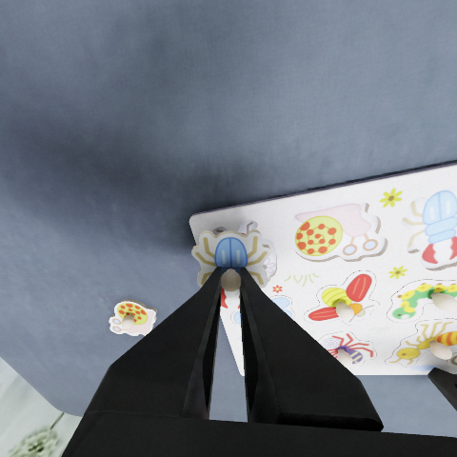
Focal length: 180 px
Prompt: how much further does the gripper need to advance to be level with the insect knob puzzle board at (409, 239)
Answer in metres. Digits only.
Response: 0.031

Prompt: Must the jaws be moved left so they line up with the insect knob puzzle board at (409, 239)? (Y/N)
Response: N

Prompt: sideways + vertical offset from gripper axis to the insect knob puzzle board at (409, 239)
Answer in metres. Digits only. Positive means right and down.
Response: [0.131, -0.011]

